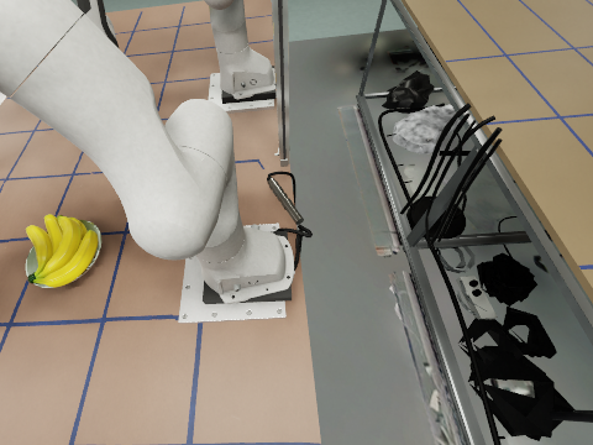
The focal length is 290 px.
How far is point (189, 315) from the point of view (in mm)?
637

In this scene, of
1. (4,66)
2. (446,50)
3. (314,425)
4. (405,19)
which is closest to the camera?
(4,66)

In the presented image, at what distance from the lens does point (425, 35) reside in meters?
1.31

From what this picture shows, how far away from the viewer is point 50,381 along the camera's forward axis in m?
0.56

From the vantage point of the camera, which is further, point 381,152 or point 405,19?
point 381,152

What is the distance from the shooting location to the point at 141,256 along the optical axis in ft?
2.38

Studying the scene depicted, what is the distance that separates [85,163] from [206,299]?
0.69 meters

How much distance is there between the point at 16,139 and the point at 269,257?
3.722ft

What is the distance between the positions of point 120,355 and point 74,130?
0.55 m

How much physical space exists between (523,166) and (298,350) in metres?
0.82

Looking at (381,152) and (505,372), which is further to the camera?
(381,152)

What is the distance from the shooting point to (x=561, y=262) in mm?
783

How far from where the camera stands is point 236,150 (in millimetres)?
935

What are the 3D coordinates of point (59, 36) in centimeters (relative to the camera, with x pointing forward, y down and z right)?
(22.0, -15.8, -20.3)

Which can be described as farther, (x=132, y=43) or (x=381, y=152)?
(x=381, y=152)

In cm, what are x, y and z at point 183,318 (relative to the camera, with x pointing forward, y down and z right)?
(63.8, 22.3, -26.9)

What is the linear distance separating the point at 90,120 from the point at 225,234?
0.26 meters

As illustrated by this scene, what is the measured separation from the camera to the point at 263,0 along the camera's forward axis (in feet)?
4.96

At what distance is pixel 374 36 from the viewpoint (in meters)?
1.82

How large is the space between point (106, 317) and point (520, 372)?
1.52 metres

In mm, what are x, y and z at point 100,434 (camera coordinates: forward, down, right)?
(523, 422, -393)

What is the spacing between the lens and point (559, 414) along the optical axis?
3.816ft

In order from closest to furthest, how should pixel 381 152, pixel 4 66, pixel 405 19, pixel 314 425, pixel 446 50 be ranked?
pixel 4 66 → pixel 314 425 → pixel 446 50 → pixel 405 19 → pixel 381 152
